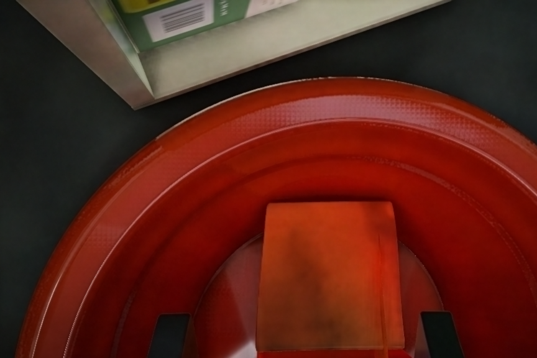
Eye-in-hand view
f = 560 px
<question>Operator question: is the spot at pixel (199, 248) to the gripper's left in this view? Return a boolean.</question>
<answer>True</answer>
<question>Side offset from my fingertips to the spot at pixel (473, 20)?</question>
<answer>Right by 2.4 in</answer>
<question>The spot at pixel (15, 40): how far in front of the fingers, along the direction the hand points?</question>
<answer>3.3 in</answer>
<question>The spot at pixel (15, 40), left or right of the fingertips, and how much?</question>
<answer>Left by 3.8 in</answer>
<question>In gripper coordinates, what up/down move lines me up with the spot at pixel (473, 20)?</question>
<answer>Up by 1.8 in</answer>
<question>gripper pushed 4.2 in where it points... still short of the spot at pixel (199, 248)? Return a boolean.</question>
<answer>False</answer>
